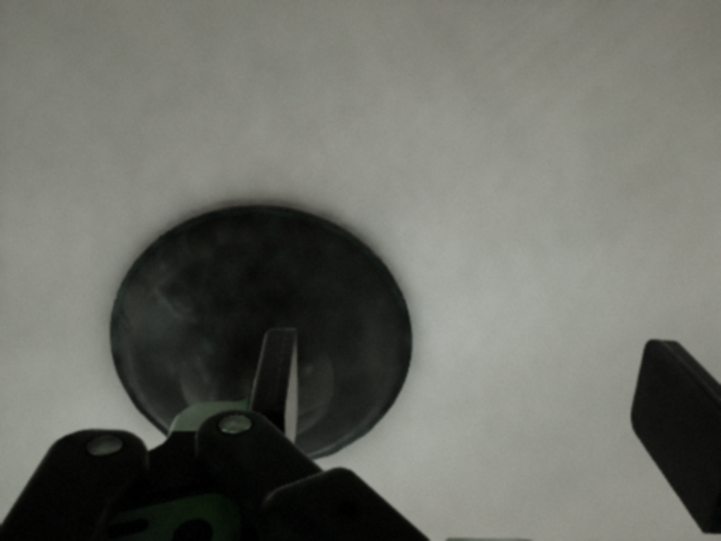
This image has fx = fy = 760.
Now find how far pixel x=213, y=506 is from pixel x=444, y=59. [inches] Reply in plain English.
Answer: Pixel x=213, y=506 lies at a distance from pixel x=444, y=59 of about 5.5 in.
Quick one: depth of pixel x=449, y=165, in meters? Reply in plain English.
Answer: The z-distance from the camera to pixel x=449, y=165 is 0.219 m.
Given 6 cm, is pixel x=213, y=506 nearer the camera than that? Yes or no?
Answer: No
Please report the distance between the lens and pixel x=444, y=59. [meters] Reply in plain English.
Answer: The distance between the lens and pixel x=444, y=59 is 0.206 m.
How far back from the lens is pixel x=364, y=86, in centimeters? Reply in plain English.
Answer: Pixel x=364, y=86 appears at a camera distance of 20.9 cm.
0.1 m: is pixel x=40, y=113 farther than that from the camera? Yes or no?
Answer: Yes
